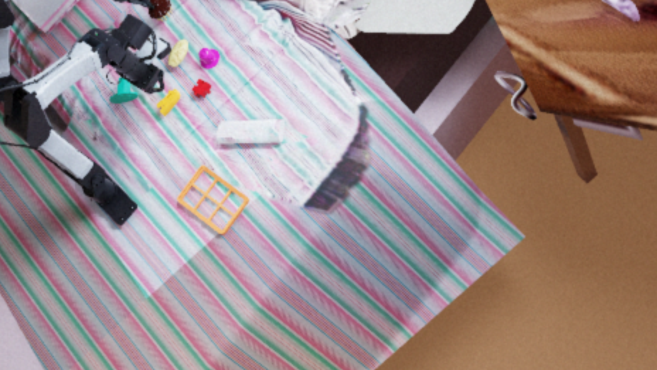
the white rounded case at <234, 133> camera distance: 2.39 m
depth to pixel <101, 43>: 2.19 m
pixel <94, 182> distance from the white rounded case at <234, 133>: 0.36 m
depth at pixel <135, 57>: 2.31 m
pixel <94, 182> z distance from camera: 2.37 m
